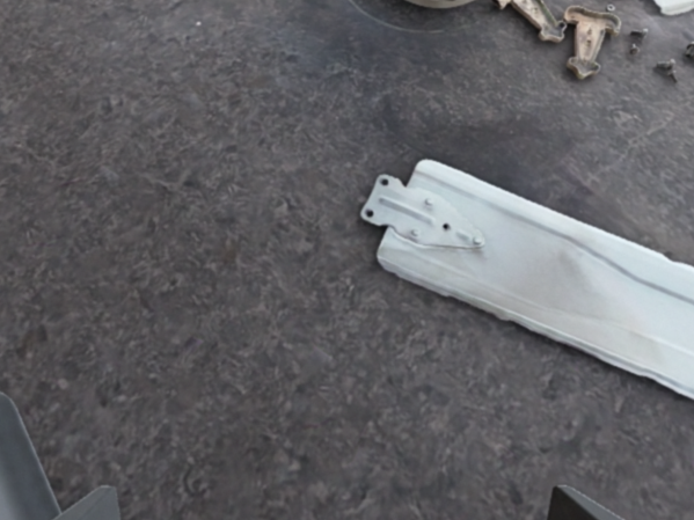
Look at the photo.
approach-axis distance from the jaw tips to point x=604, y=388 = 244 mm
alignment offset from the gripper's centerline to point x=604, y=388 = 235 mm to the right, 138 mm down
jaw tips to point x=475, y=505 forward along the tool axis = 195 mm
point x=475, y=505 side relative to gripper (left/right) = right
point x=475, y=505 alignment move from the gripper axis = 119 mm to the right, 207 mm down
